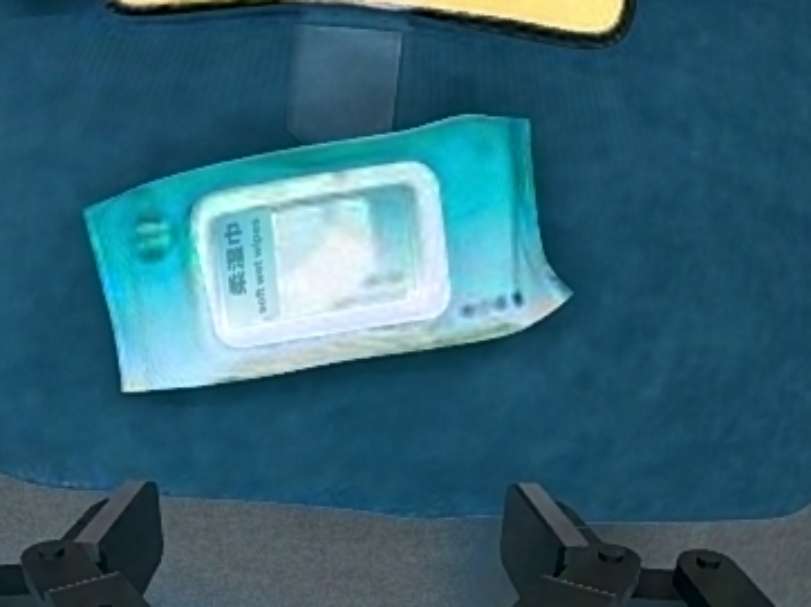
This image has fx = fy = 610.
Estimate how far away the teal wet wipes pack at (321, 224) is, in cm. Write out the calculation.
Actual size ~ 9.4 cm
Opposite edges: (306, 145), (348, 360)
Size in pixels = sqrt((348 - 306)**2 + (360 - 145)**2) = 219 px
Distance = focal length * actual size / size in pixels = 610 * 9.4 / 219 = 26.2 cm
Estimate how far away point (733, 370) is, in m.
0.299
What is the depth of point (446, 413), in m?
0.304
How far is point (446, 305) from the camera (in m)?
0.246
